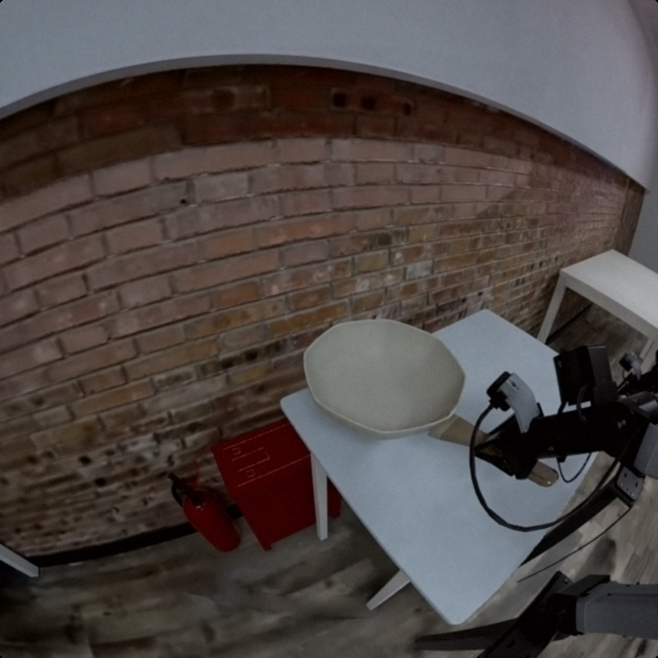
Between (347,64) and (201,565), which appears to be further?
(201,565)

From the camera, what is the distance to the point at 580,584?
218 mm

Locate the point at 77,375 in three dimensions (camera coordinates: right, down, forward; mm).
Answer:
(-575, 107, 567)

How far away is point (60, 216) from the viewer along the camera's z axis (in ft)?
1.35

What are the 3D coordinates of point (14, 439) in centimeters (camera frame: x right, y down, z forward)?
(-83.5, 29.3, 51.6)

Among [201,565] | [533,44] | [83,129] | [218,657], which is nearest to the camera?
[83,129]

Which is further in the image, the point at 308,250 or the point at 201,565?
the point at 201,565

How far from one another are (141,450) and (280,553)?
67.9 cm

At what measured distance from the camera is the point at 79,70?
22.6 cm

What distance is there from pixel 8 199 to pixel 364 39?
0.69m

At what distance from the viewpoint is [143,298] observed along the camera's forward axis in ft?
1.90

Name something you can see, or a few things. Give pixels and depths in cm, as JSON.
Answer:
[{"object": "cream pan", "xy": [367, 372], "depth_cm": 68.6}, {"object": "red fire extinguisher", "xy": [207, 510], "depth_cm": 82.8}]

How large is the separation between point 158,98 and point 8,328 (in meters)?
0.55

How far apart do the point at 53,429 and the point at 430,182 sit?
1210mm

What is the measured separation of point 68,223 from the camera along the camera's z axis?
0.42 m

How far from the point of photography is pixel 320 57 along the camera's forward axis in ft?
1.25

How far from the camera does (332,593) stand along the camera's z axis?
0.88 m

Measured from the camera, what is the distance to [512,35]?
0.48 meters
